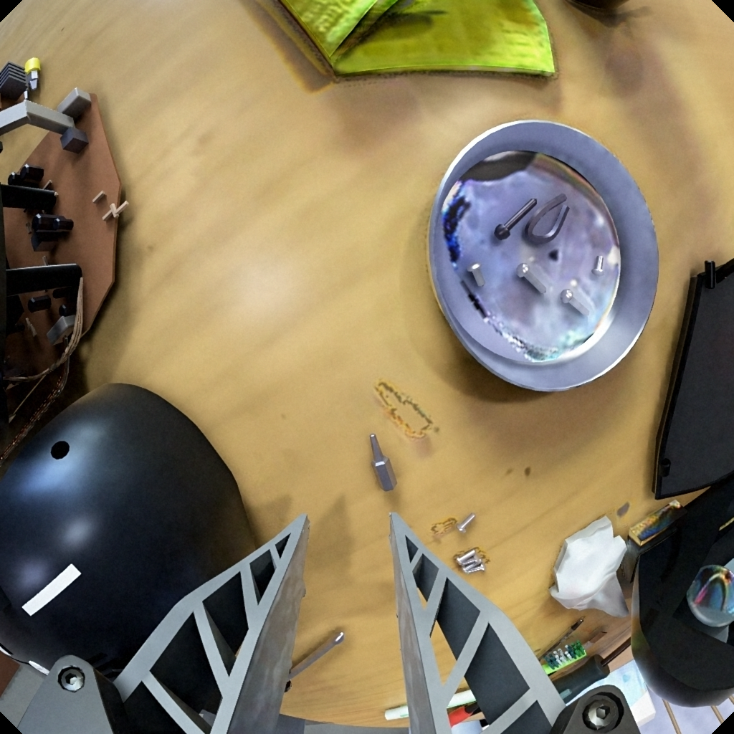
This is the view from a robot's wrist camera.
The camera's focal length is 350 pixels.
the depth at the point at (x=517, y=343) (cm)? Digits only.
11.6
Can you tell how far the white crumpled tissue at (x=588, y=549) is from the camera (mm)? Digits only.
140
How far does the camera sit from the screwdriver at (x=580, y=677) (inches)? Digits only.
7.3
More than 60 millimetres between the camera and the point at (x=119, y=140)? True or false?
true
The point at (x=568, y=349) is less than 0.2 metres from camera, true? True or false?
true
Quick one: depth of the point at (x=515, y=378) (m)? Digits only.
0.103
